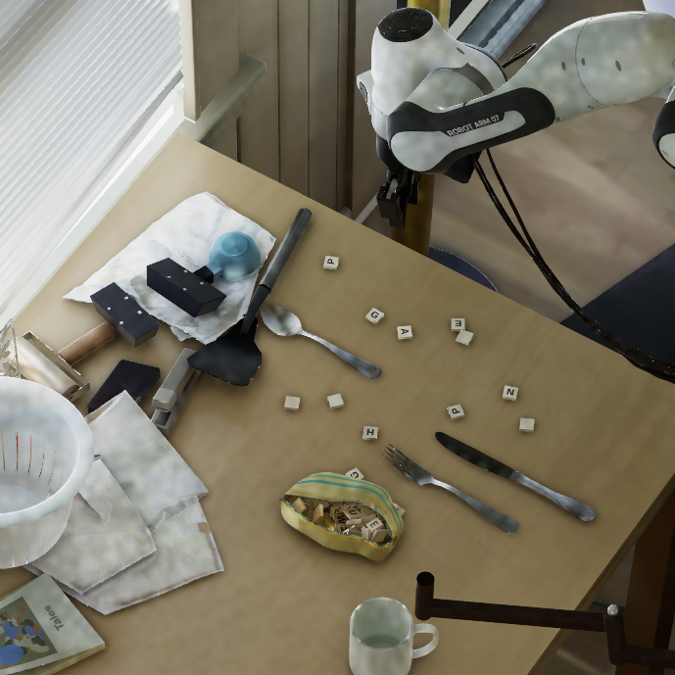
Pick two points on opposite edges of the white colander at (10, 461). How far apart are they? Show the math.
Real size ~ 25.3 cm
Edges: (10, 377), (10, 567)
Apparent size = 567 - 377 = 190 px
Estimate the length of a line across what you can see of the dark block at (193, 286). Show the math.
Real size ~ 11.0 cm
Edges: (155, 261), (219, 304)
Apparent size = sqrt((219 - 155)**2 + (304 - 261)**2) = 77 px
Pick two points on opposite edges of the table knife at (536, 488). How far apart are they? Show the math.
Real size ~ 24.5 cm
Edges: (435, 438), (595, 518)
Apparent size = sqrt((595 - 435)**2 + (518 - 438)**2) = 179 px
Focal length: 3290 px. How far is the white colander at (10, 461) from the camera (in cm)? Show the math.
Depth = focal length * real size / apparent size = 3290 * 25.3 / 190 = 438.1 cm
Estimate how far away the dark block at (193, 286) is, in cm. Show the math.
Depth = focal length * real size / apparent size = 3290 * 11.0 / 77 = 470.0 cm
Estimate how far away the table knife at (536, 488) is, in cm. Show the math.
Depth = focal length * real size / apparent size = 3290 * 24.5 / 179 = 450.3 cm
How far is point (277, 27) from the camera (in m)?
4.970
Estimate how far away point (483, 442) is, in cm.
447.0
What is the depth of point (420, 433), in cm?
448.4
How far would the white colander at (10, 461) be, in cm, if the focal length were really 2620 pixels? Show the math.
Depth = focal length * real size / apparent size = 2620 * 25.3 / 190 = 348.9 cm
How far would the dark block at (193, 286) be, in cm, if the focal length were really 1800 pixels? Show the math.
Depth = focal length * real size / apparent size = 1800 * 11.0 / 77 = 257.1 cm
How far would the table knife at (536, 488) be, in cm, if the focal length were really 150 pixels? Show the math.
Depth = focal length * real size / apparent size = 150 * 24.5 / 179 = 20.5 cm
